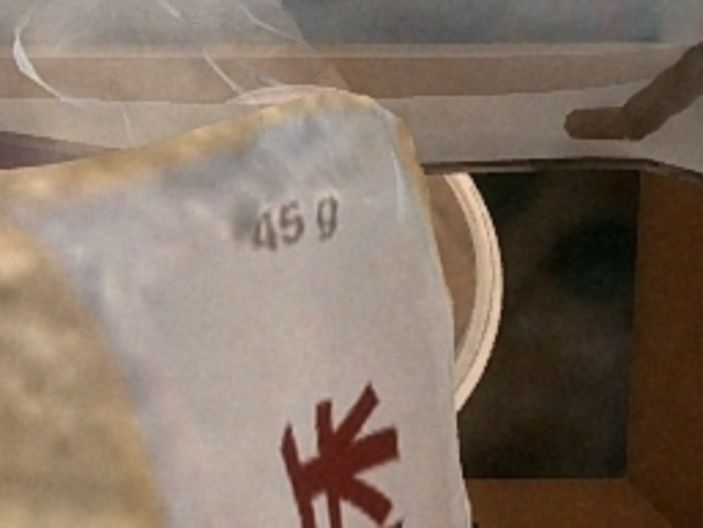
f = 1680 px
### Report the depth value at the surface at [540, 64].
35.5 cm

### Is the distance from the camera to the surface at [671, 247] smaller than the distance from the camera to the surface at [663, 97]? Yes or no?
no

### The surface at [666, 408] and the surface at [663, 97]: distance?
24.5 cm

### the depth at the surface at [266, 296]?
11.4 cm

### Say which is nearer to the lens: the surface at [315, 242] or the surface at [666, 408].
the surface at [315, 242]

